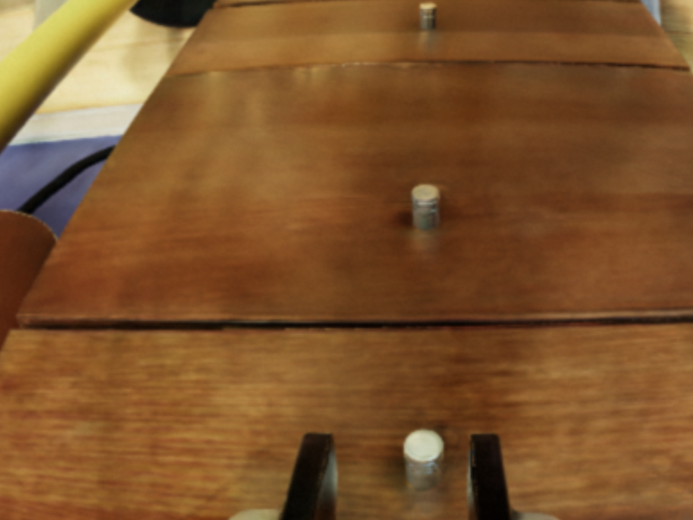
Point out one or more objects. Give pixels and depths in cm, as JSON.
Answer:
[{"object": "drawer", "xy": [333, 212], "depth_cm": 31.5}]

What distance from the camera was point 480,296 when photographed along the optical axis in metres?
0.266

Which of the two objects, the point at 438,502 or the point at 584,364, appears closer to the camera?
the point at 438,502

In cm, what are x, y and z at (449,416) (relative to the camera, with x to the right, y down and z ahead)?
(3.3, 5.2, 22.3)

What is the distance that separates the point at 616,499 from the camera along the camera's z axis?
19.1 centimetres

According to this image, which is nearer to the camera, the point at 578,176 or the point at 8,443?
the point at 8,443

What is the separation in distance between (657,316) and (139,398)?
0.645ft

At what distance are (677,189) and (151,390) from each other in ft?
0.829

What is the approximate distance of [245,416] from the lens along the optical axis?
0.761 ft

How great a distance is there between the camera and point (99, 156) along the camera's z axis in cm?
110.2

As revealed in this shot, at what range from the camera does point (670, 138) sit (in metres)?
0.344

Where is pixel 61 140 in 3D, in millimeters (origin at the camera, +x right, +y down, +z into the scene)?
(-557, -231, 1276)

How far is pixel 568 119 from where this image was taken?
0.364 meters

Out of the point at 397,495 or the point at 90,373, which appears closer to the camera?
the point at 397,495

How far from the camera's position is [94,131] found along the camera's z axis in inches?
49.88

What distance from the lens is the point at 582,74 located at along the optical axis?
0.405 metres

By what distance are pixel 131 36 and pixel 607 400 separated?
1.200m

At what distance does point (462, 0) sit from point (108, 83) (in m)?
0.962
